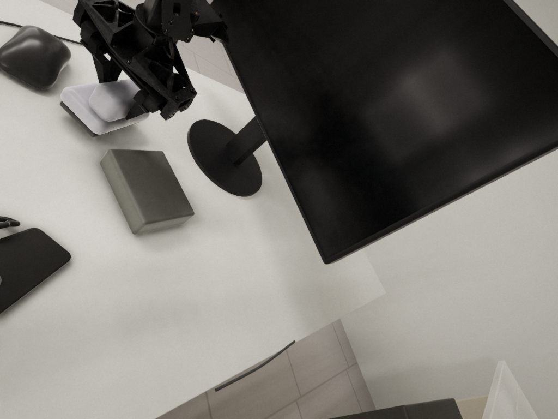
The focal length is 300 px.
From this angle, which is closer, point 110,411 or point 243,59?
point 110,411

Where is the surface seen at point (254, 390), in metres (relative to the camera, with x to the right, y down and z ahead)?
(-0.104, 0.756, 1.257)

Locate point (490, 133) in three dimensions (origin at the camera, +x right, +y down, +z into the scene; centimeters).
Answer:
(24.7, -8.8, 35.1)

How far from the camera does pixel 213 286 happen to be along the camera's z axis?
0.464 m

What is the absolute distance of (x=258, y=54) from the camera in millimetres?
571

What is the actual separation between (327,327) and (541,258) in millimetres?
1142

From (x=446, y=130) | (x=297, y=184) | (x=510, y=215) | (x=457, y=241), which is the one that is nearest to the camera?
(x=446, y=130)

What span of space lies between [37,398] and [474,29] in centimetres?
59.8

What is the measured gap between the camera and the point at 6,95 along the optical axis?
381 millimetres

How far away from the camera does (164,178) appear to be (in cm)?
45.5

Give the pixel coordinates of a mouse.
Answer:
[32, 59]

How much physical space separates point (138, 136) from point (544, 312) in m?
1.791

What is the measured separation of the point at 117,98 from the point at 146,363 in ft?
1.087

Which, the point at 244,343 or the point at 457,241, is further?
the point at 457,241

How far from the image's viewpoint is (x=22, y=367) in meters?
0.266

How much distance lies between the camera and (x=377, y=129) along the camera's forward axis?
0.431 metres

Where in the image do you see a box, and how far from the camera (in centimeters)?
(165, 201), 43.5 centimeters

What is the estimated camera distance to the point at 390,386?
1748mm

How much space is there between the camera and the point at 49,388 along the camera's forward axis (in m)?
0.272
